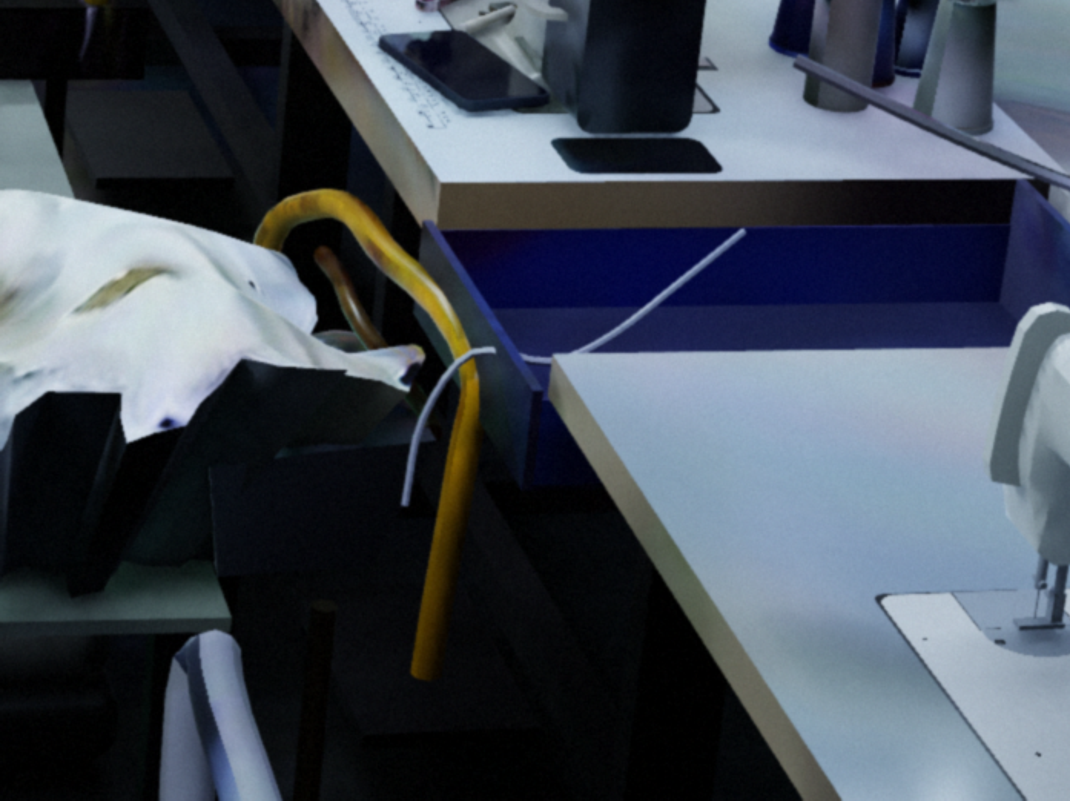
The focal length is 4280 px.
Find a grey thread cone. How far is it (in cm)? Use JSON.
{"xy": [954, 79], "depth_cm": 355.4}
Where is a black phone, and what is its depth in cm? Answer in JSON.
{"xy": [478, 69], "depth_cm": 355.6}
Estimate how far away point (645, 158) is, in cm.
343.7
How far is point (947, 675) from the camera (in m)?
2.64
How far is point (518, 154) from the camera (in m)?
3.42
